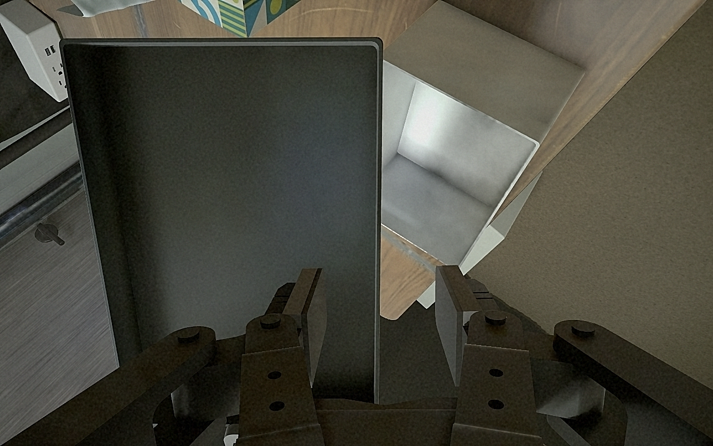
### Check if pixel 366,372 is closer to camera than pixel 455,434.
No.

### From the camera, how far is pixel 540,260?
Around 1765 mm.

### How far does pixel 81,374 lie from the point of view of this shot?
Around 1651 mm.

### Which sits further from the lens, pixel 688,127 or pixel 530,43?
Pixel 688,127.

